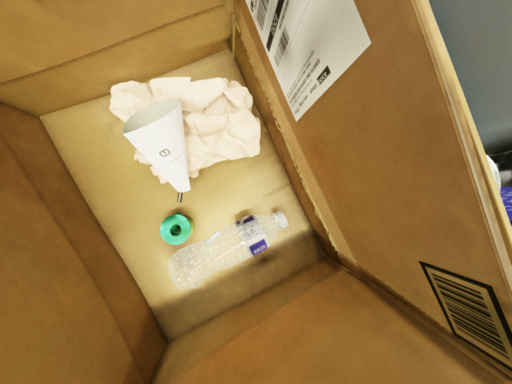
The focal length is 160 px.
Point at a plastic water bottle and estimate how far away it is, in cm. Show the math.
Location: (192, 265)
Edge pixels: (171, 278), (278, 218)
Span in pixels = √((278 - 171)² + (278 - 218)²) = 123 px
True span ≈ 19.2 cm
Depth = focal length × true span / span in pixels = 160 × 19.2 / 123 = 25.0 cm
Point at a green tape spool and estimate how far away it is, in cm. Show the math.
Location: (166, 231)
Edge pixels: (166, 218), (187, 238)
Span in pixels = √((187 - 166)² + (238 - 218)²) = 29 px
True span ≈ 4.8 cm
Depth = focal length × true span / span in pixels = 160 × 4.8 / 29 = 26.5 cm
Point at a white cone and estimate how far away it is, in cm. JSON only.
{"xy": [152, 125], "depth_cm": 18.6}
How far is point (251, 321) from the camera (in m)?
0.266
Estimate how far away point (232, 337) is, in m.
0.255
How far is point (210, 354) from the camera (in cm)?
24.1
